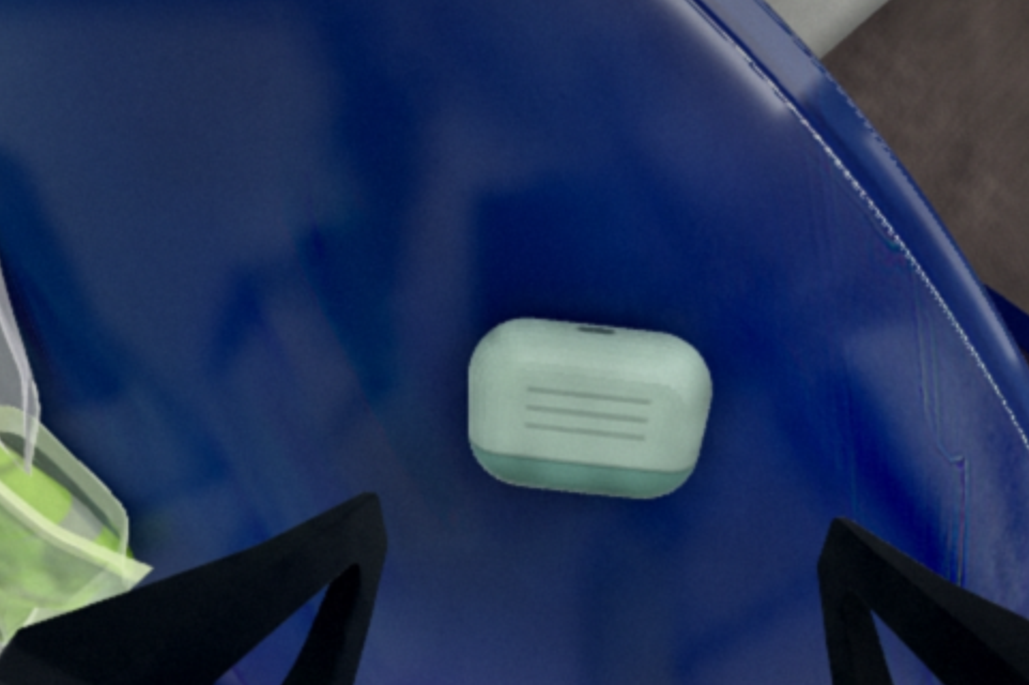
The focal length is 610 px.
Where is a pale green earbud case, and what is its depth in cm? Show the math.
Position in the image: (578, 377)
Opposite edges: (468, 395), (705, 421)
Apparent size = √((705 - 468)² + (421 - 395)²) = 238 px
Real size ≈ 5.8 cm
Distance from the camera = focal length × real size / apparent size = 610 × 5.8 / 238 = 14.9 cm
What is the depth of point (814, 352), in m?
0.156
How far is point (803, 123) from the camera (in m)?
0.129
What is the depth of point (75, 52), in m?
0.117
